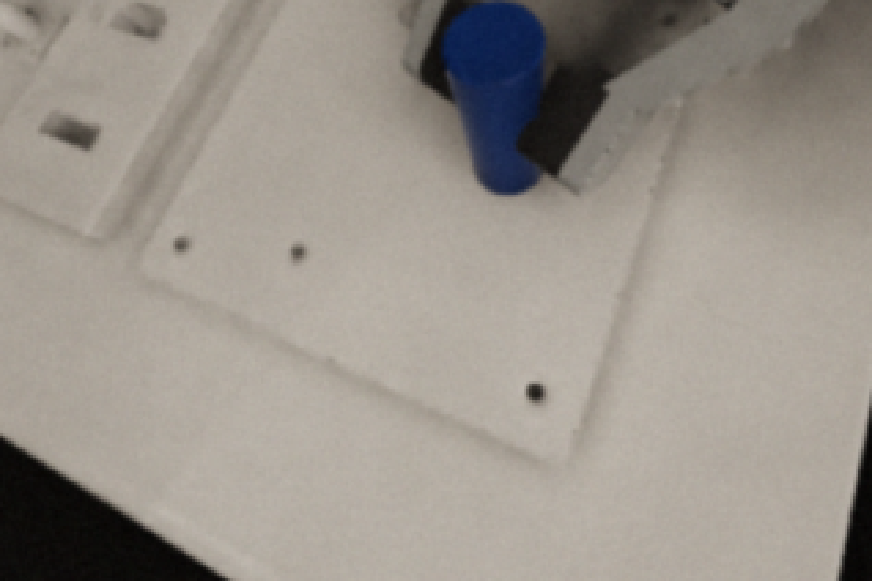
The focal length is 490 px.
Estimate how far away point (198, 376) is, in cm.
11.6
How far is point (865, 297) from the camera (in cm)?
9.9
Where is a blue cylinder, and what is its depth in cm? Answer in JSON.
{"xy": [503, 53], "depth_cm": 7.2}
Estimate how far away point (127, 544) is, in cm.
11.4
